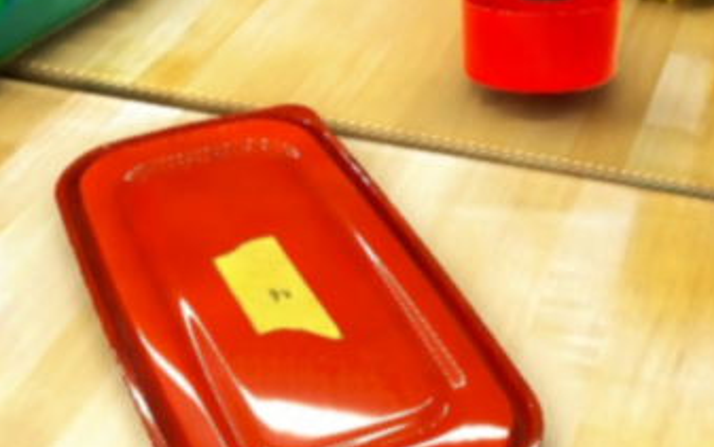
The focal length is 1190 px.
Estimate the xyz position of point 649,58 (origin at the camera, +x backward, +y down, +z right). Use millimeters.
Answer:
(-579, -81, 144)

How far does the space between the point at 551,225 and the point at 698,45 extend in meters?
0.174

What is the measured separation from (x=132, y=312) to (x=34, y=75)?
0.215 m

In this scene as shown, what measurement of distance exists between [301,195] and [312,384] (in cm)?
10.7

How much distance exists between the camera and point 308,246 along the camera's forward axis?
44.1cm

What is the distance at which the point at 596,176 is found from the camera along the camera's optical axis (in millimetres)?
504

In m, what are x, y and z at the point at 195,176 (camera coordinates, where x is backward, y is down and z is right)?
(-0.482, -0.018, -0.063)

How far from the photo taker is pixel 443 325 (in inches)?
15.88

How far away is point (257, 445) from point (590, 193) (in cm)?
19.6

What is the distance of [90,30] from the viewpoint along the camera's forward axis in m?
0.617

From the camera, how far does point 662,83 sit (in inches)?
22.02

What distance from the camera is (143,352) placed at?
1.328 ft

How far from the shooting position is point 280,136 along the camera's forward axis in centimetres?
50.5

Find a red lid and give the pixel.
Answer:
[320,433]

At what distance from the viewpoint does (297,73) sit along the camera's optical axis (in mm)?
577
